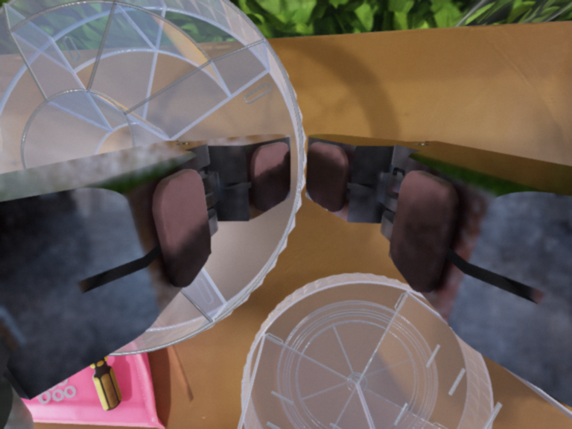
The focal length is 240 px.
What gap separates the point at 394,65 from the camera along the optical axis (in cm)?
25.2

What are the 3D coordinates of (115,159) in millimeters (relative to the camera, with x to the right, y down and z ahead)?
(-44, -14, 62)

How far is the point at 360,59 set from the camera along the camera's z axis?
25.3cm

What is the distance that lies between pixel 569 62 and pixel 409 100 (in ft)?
0.527

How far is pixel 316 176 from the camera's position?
11.9 centimetres

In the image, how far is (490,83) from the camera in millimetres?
248

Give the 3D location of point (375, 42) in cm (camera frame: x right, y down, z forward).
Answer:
(9.3, -17.9, 25.2)

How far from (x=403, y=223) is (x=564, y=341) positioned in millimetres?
36

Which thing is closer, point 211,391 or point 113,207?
point 113,207

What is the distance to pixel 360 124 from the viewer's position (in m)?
0.255

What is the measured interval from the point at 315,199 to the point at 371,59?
0.214 m

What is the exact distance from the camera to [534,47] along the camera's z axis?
245mm

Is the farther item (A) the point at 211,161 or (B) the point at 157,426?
(B) the point at 157,426

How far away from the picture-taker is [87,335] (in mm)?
47

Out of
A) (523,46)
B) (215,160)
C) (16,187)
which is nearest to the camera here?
(16,187)

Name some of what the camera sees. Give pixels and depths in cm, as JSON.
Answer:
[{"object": "screwdriver", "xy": [114, 396], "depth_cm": 25.5}]

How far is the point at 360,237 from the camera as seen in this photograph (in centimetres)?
25.7

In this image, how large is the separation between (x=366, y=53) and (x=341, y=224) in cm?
18.1
